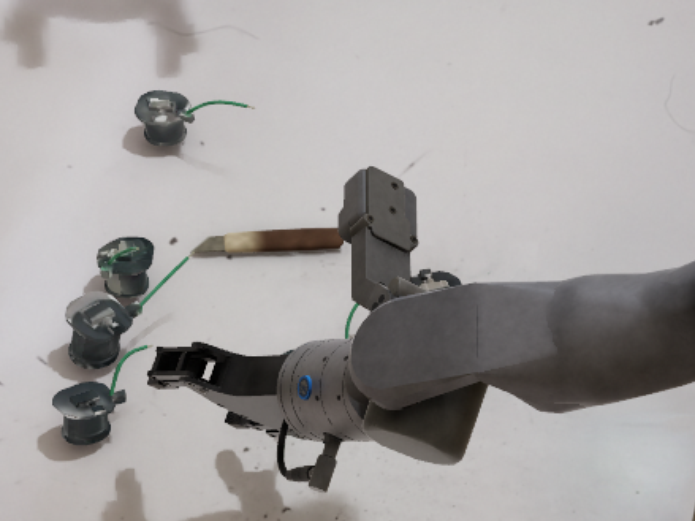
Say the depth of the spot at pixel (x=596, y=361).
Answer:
5.8 feet
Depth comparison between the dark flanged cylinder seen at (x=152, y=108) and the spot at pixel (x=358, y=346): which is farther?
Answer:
The dark flanged cylinder seen at (x=152, y=108)
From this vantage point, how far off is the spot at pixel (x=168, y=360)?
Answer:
6.7 feet
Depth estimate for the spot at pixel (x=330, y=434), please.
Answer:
6.3 feet
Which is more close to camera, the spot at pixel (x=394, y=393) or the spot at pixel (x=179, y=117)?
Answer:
The spot at pixel (x=394, y=393)
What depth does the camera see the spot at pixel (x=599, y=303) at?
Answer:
5.9 feet
